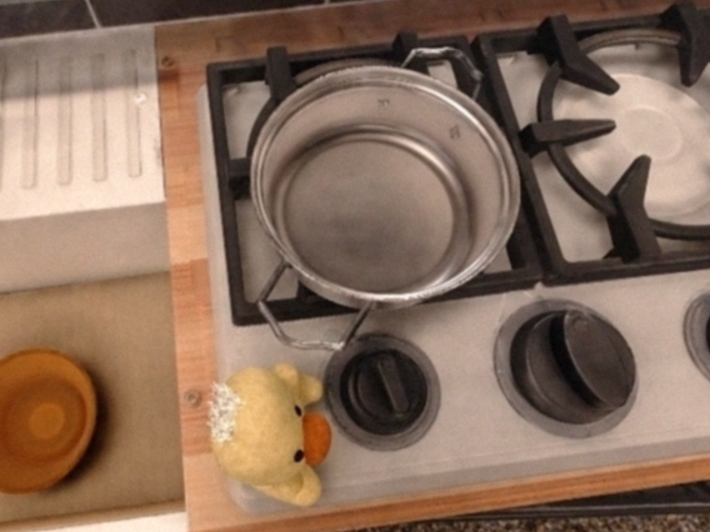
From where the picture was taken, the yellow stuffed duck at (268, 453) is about 0.136 meters away.
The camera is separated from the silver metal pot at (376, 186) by 0.220 meters.
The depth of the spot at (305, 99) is 0.200 meters.
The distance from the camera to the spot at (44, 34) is 0.262 meters.
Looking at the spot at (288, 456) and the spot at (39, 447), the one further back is the spot at (39, 447).
